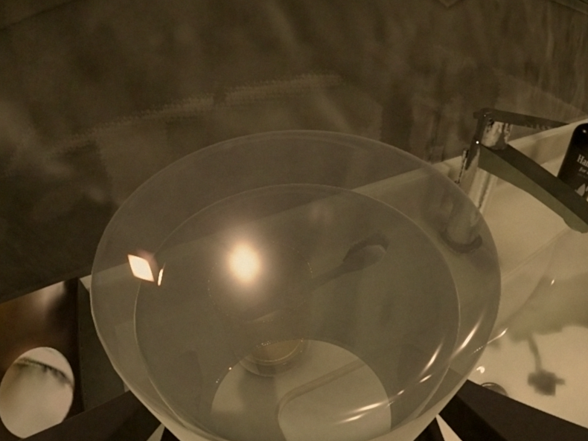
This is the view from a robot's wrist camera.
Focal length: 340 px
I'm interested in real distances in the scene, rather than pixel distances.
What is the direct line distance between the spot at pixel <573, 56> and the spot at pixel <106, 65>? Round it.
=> 64 cm.
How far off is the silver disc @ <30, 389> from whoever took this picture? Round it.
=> 16 cm.
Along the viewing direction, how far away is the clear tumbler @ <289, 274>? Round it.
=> 4 cm.
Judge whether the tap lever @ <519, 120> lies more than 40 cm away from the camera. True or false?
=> False.
